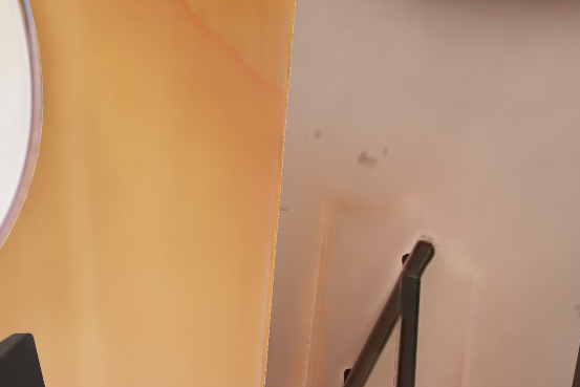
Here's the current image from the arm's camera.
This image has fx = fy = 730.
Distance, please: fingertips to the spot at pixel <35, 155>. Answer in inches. 3.8 in.
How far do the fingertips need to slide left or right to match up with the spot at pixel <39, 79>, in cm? Left by 6.5 cm.
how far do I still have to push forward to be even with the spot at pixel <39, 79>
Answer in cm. 6.7 cm.
